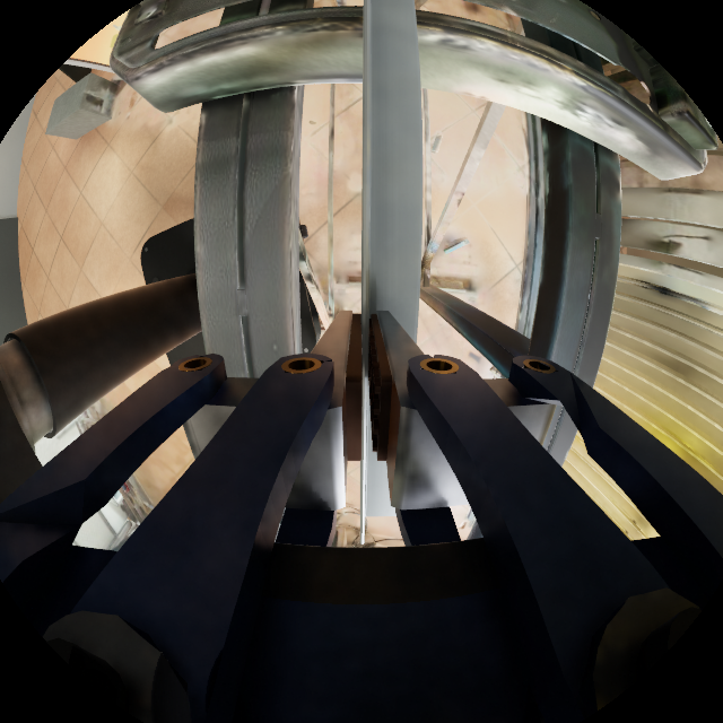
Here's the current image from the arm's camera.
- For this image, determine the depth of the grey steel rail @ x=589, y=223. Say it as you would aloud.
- one hundred forty-eight millimetres
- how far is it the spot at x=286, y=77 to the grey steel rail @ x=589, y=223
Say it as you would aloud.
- two hundred twenty-three millimetres
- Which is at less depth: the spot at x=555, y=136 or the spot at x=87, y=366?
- the spot at x=555, y=136
